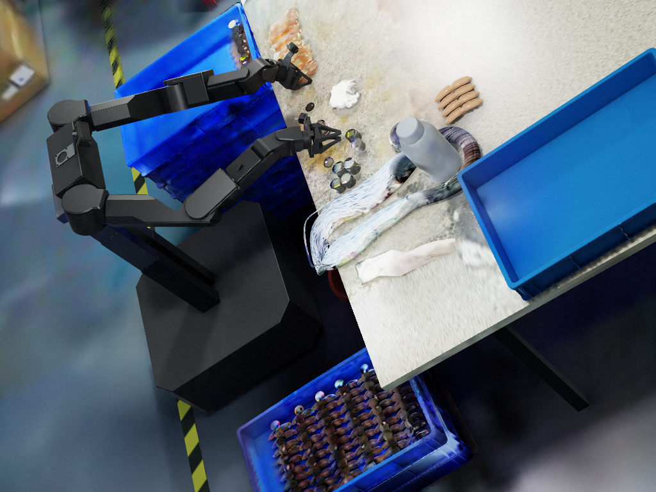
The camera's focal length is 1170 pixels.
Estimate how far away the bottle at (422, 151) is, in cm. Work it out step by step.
Physical span ≈ 11.0 cm
Opposite edges: (412, 162), (441, 134)
Span in the image = √((441 - 412)² + (162 - 134)²) = 40 px
Depth = focal length × physical span / span in the image = 1170 × 11.0 / 40 = 321.8 cm
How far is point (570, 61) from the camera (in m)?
3.26
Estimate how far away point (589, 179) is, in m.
3.03
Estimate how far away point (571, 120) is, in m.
3.11
